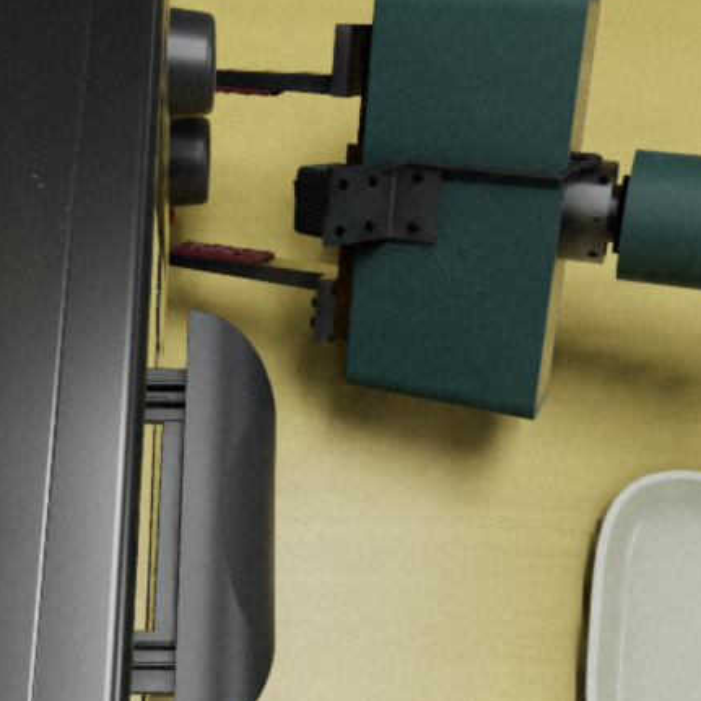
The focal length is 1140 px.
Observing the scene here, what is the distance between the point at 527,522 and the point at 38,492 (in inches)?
10.76

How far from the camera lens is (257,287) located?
0.53 metres

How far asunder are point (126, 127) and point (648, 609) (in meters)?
0.30

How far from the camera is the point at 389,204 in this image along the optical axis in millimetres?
415

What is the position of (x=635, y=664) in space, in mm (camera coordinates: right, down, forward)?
(117, 130, 480)

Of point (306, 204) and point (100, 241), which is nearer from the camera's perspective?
point (100, 241)

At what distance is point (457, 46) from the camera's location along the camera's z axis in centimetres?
39.8

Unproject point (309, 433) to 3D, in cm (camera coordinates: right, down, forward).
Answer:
(-1.8, 3.7, 50.4)

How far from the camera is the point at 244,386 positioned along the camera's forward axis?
321mm

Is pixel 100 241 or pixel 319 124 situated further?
pixel 319 124

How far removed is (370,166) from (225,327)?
0.10 metres

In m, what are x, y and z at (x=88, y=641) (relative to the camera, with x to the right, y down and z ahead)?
(-0.063, 0.070, 0.268)

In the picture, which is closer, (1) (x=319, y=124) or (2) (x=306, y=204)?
(2) (x=306, y=204)

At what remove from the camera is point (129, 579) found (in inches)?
10.88

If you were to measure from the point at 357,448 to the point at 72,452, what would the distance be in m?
0.23

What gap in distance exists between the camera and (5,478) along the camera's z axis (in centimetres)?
27.9

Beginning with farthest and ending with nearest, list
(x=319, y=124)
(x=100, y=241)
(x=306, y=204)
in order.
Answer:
(x=319, y=124) → (x=306, y=204) → (x=100, y=241)

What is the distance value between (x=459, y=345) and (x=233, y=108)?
208 millimetres

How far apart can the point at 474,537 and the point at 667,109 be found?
0.821 ft

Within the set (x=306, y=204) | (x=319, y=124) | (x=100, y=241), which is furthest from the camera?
(x=319, y=124)

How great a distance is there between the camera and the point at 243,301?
525 mm

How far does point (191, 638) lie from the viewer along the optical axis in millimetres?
289

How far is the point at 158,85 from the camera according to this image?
0.34 metres
